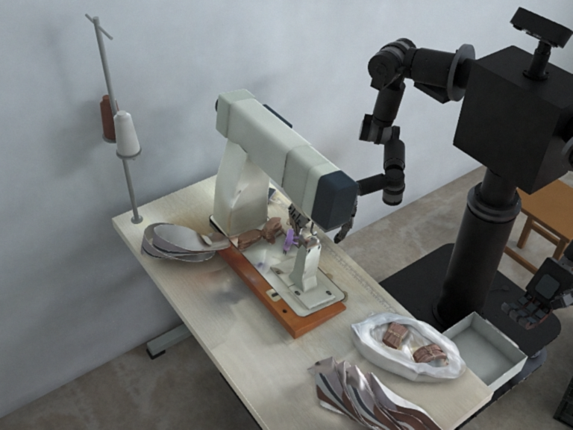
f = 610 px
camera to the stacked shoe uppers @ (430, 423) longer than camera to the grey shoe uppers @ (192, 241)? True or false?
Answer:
False.
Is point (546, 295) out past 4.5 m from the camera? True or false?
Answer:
False.
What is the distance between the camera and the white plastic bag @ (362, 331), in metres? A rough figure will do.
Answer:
1.7 m.
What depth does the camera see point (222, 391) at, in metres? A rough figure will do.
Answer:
2.5 m.
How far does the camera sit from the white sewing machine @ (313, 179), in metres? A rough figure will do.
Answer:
1.6 m.
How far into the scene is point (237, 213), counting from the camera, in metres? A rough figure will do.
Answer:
1.9 m.
